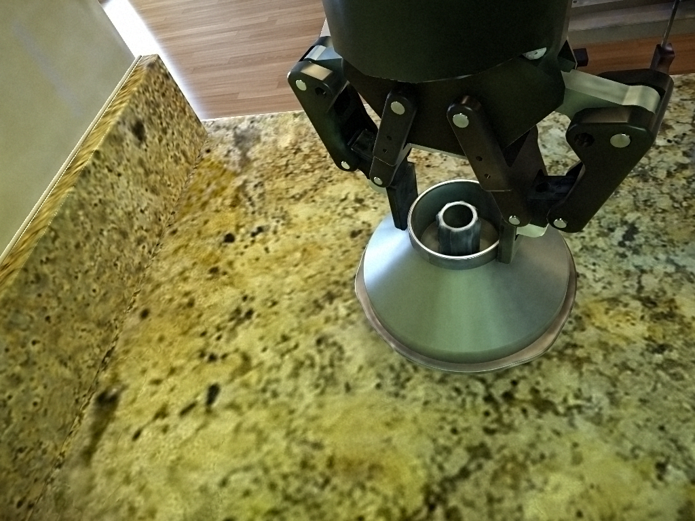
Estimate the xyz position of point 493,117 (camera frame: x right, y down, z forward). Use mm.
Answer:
(51, -50, 149)

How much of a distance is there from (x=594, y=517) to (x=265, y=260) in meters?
0.29

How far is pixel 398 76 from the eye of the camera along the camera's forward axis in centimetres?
12.2

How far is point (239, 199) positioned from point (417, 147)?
276 millimetres

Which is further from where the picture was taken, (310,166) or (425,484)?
(310,166)

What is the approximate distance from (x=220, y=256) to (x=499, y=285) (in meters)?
0.25

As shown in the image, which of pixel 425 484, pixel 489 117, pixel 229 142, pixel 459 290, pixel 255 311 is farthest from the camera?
pixel 229 142

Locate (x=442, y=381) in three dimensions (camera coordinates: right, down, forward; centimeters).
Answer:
(6.3, 8.0, 28.2)

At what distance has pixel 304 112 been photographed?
18.72 inches

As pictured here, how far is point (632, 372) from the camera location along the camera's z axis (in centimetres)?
25.9

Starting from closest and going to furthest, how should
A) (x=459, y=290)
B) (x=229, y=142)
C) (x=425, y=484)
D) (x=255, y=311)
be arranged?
(x=459, y=290) → (x=425, y=484) → (x=255, y=311) → (x=229, y=142)

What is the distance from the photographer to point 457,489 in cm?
24.7

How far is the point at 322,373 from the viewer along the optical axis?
0.30 m

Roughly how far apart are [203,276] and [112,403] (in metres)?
0.12

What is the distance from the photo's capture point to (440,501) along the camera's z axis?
9.65 inches

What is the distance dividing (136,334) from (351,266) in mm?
192

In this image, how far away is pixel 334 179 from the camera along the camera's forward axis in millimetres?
408

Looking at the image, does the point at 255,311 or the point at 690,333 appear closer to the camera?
the point at 690,333

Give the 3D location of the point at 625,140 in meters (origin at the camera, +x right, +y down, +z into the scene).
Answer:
(0.083, -0.036, 0.127)

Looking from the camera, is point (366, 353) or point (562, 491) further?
point (366, 353)

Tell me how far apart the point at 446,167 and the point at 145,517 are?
35.3 centimetres

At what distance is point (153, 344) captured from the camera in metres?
0.35

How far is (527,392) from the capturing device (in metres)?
0.27
